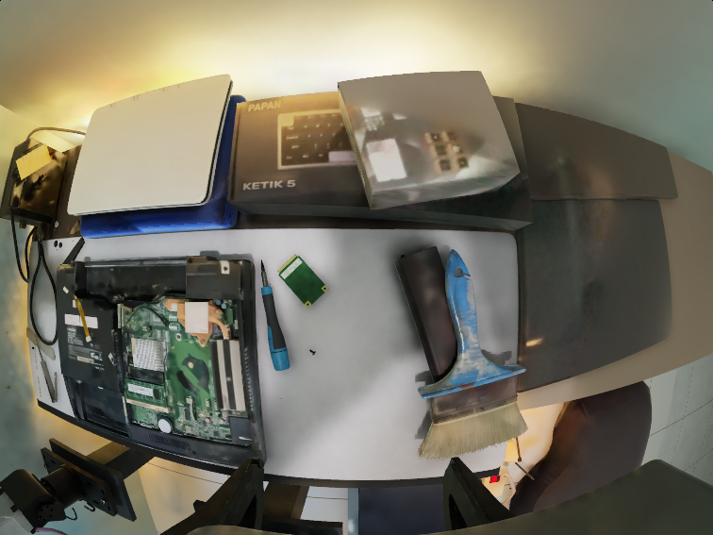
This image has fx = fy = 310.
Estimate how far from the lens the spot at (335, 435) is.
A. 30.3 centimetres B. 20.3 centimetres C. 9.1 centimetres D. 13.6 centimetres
A
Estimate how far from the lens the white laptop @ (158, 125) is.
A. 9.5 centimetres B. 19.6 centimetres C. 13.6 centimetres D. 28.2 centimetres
D
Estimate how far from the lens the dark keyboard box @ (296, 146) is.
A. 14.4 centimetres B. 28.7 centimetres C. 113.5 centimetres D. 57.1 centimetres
B
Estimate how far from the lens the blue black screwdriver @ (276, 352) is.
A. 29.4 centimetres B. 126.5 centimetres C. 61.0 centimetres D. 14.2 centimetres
A
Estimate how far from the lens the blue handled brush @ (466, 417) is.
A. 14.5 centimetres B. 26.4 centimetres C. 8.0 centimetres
B
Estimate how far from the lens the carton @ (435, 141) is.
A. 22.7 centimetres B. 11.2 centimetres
A
